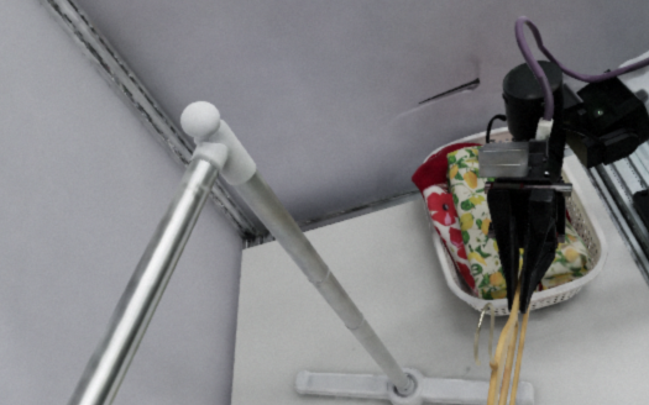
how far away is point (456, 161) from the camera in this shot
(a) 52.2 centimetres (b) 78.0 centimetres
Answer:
(b) 78.0 centimetres
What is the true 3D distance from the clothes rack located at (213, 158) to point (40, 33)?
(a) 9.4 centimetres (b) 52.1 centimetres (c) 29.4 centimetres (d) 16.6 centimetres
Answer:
(b) 52.1 centimetres
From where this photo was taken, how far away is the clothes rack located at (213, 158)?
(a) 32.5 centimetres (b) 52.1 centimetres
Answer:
(a) 32.5 centimetres
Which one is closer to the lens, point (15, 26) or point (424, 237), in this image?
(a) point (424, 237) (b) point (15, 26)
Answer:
(b) point (15, 26)
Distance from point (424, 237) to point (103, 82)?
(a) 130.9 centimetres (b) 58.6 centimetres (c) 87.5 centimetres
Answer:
(b) 58.6 centimetres
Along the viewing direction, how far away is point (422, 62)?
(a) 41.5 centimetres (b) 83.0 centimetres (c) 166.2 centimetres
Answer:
(b) 83.0 centimetres
